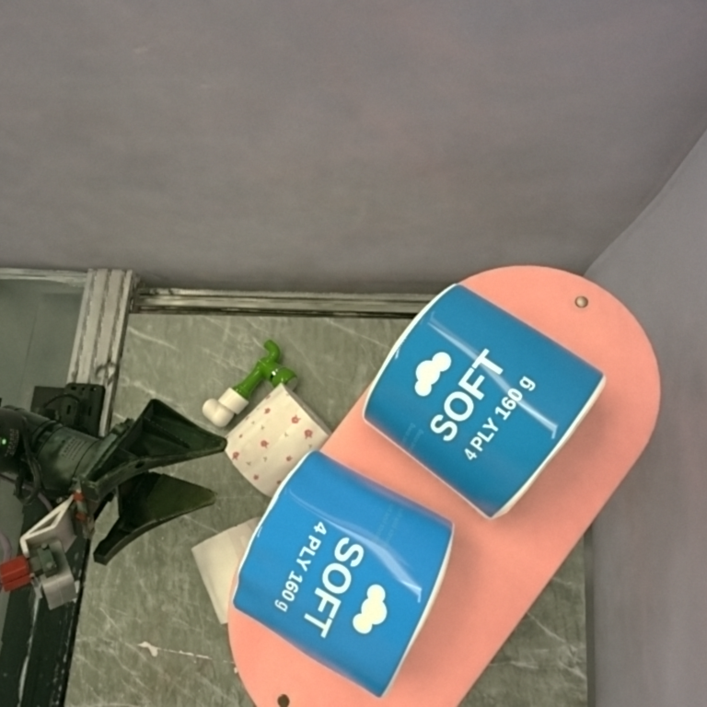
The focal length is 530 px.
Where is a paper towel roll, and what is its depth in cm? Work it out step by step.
Location: (360, 546)
Edges: (257, 526), (427, 615)
Size in the image = sqrt((427 - 257)**2 + (615 - 526)**2) = 192 px
Real size ~ 10.2 cm
Distance from the camera = focal length * real size / size in the image = 530 * 10.2 / 192 = 28.2 cm
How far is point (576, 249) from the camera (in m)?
0.69
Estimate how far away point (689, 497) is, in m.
0.46
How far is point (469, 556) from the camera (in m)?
0.37
